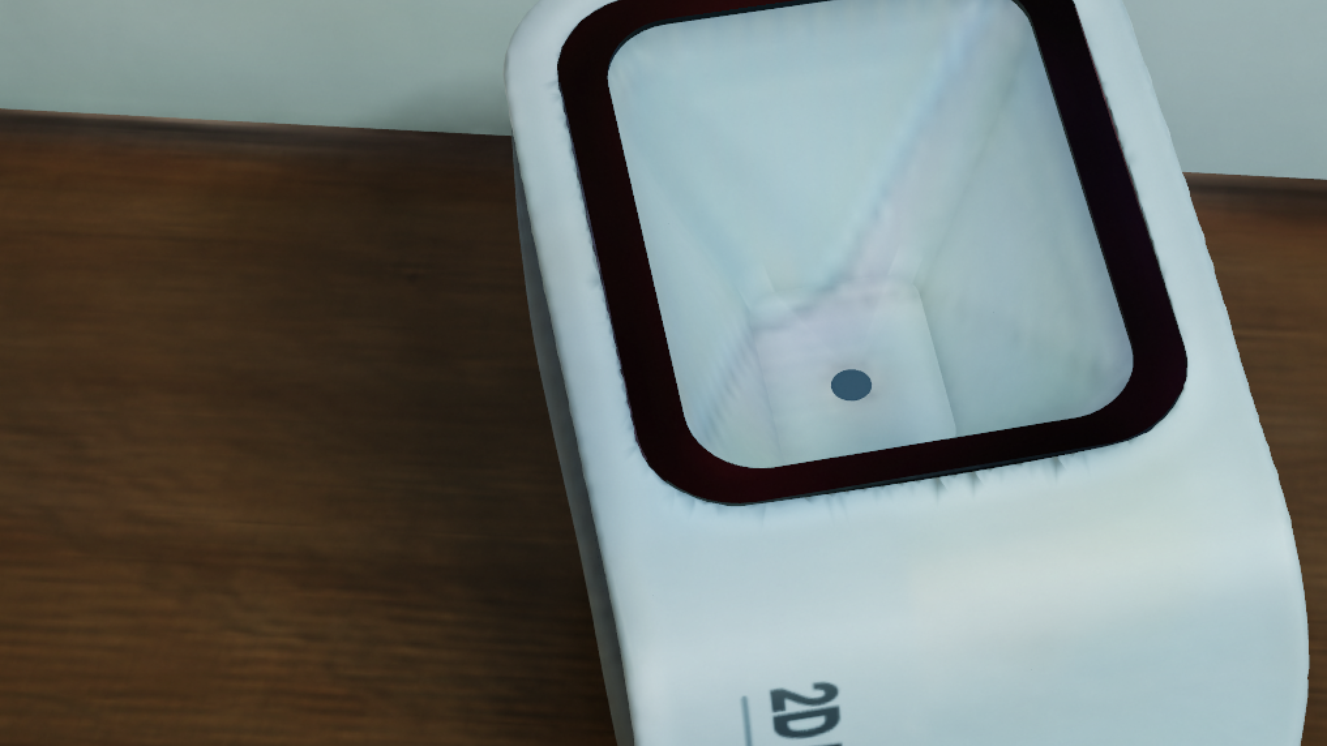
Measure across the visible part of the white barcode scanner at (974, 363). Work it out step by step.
Physical size ~ 9.0 cm
Edges: (552, 426), (1230, 325)
Apparent size = sqrt((1230 - 552)**2 + (426 - 325)**2) = 685 px
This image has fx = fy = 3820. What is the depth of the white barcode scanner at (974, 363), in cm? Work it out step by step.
Depth = focal length * physical size / apparent size = 3820 * 9.0 / 685 = 50.2 cm
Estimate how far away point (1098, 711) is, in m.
0.490
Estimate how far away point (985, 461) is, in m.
0.491
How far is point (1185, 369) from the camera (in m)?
0.500
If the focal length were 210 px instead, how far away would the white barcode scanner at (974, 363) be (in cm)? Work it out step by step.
Depth = focal length * physical size / apparent size = 210 * 9.0 / 685 = 2.8 cm
